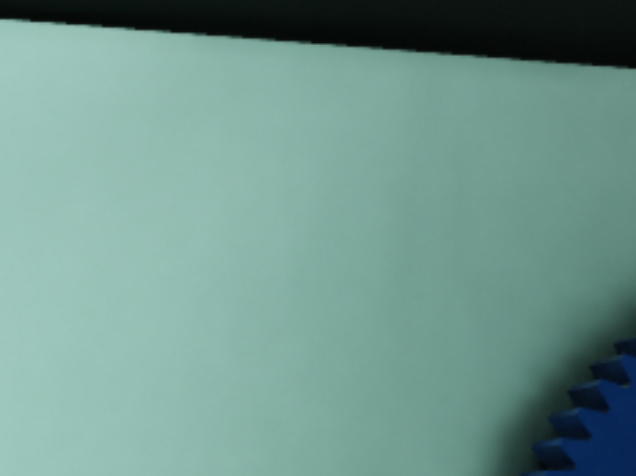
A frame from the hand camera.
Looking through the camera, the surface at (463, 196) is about 21cm away.
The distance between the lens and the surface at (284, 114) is 21cm.
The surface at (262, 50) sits 21cm from the camera.
